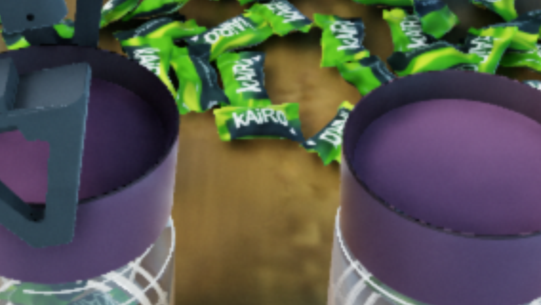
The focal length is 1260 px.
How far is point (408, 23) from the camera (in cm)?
67.4
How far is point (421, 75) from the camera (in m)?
0.49
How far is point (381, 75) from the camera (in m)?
0.64
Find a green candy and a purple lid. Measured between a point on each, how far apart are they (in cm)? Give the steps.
Green candy: at (231, 122), depth ~ 62.1 cm
Purple lid: at (511, 161), depth ~ 47.1 cm
Offset across the image ~ 9.1 cm
Depth offset = 62.1 - 47.1 = 15.0 cm
Distance = sqrt(offset across the image**2 + depth offset**2) = sqrt(9.1**2 + 15.0**2) = 17.5 cm
